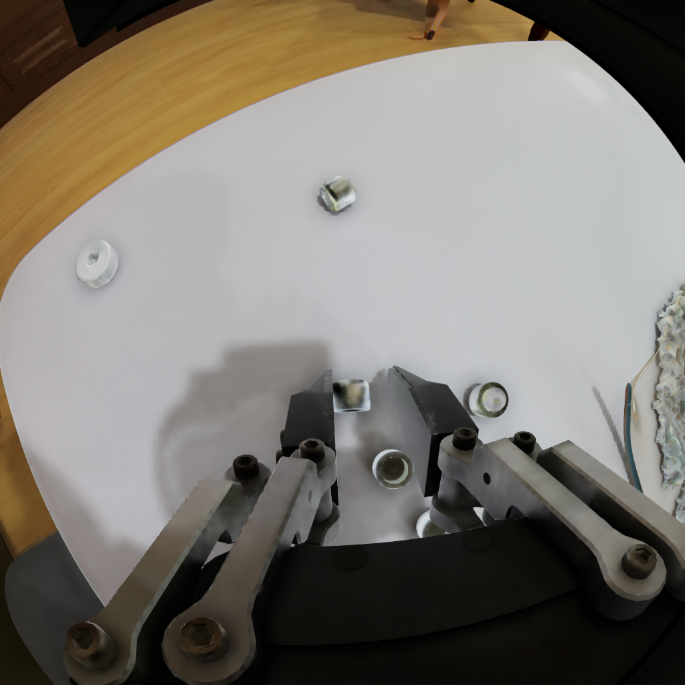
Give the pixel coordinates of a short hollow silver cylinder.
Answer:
(353, 390)

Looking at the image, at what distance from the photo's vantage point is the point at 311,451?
0.215ft

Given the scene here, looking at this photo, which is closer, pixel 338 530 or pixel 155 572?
pixel 155 572

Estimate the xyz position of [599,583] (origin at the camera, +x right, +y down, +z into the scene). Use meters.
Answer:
(0.032, 0.030, 0.027)

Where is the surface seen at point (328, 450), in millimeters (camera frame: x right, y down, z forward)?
(-3, 23, 70)

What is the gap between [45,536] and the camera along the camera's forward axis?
1.047 ft

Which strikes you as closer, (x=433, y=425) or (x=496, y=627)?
(x=496, y=627)

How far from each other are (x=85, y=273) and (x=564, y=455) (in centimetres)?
19.9

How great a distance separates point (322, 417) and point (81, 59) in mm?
1821

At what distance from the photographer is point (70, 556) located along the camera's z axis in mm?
286

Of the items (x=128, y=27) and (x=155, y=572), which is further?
(x=128, y=27)

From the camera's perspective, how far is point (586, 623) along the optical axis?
0.026 metres

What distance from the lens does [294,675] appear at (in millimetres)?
25

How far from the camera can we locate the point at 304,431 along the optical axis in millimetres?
81

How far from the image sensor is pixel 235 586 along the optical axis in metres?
0.032

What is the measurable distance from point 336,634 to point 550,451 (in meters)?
0.048

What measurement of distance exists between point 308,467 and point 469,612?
3.4 cm

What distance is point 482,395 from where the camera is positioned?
0.435ft
